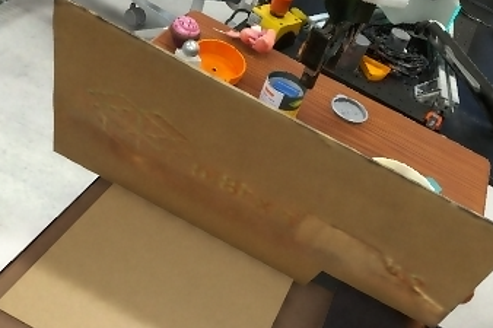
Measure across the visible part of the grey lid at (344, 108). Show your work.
True span ≈ 6.9 cm
Edge pixels: (331, 101), (366, 119)
Span in the image = √((366 − 331)² + (119 − 101)²) = 39 px
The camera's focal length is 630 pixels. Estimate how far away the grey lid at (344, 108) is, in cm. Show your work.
Depth = focal length × true span / span in the image = 630 × 6.9 / 39 = 111.5 cm
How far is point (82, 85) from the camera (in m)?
0.817
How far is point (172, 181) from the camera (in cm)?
87.3
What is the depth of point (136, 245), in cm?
85.9
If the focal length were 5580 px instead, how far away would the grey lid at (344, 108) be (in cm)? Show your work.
Depth = focal length × true span / span in the image = 5580 × 6.9 / 39 = 987.2 cm
